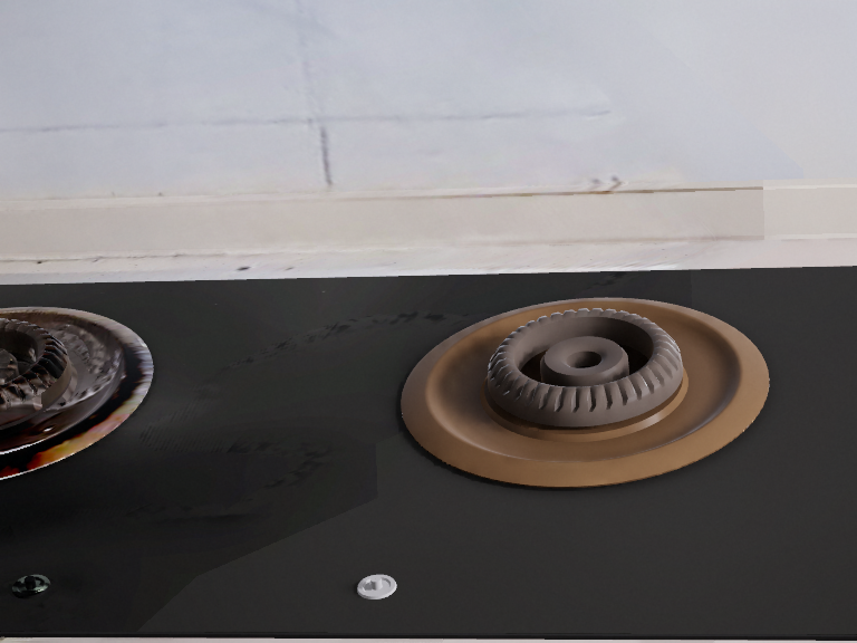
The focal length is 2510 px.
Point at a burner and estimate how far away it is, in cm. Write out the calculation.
Pixel: (602, 383)
Edge pixels: (488, 367), (682, 367)
Size in pixels = 682 − 488 = 194 px
True size ≈ 11.8 cm
Distance = focal length × true size / size in pixels = 2510 × 11.8 / 194 = 152.7 cm
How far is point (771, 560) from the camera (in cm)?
136.6
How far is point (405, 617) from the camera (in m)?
1.355
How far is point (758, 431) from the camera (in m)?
1.481
